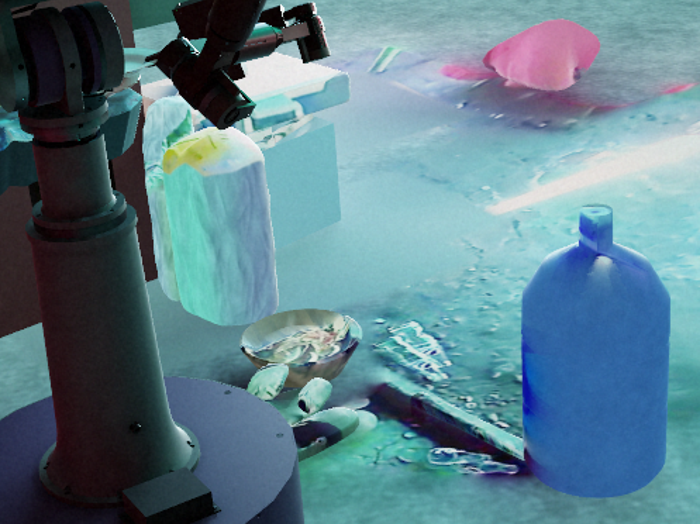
What depth would a depth sensor at the camera report for the plastic bag at <196, 178>? A rough figure will do.
Approximately 3.1 m.
What depth would a depth sensor at the camera report for the surface at <23, 123>? A rough figure will do.
Approximately 1.9 m.
What depth would a depth sensor at the camera report for the surface at <144, 507>? A rough figure will do.
Approximately 2.0 m.
What depth would a depth sensor at the camera report for the surface at <210, 514>? A rough figure will do.
Approximately 2.0 m.
What depth would a depth sensor at the camera report for the surface at <79, 390>? A rough figure will do.
Approximately 2.0 m.
